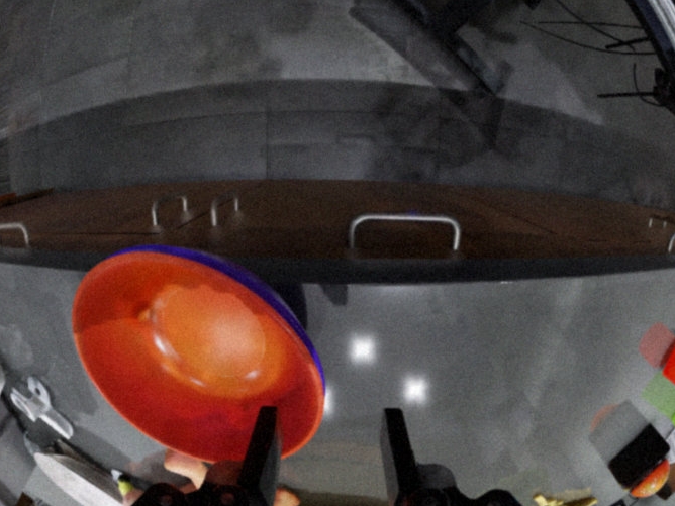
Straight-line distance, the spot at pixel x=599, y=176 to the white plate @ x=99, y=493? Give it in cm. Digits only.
194.1
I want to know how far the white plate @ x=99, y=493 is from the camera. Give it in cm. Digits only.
28.7
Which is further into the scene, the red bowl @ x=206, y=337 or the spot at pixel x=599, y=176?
spot at pixel x=599, y=176
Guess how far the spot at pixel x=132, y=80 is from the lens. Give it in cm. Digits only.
87.8
